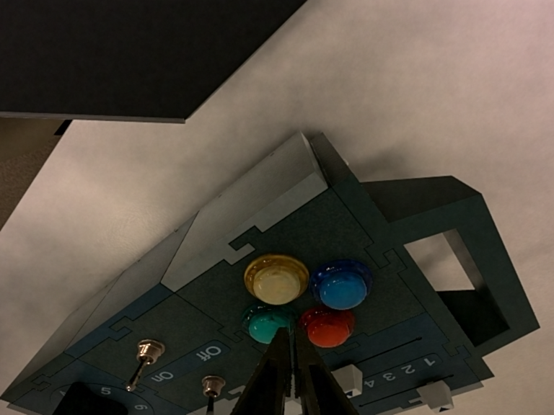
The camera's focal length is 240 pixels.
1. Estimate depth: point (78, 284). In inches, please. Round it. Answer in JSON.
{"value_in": 9}
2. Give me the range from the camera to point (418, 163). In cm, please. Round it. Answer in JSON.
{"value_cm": 18}
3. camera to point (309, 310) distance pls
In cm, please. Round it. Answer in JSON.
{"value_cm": 14}
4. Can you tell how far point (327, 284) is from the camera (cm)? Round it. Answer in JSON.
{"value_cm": 12}
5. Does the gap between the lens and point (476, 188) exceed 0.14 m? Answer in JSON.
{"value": true}
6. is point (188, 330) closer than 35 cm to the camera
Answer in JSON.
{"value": true}
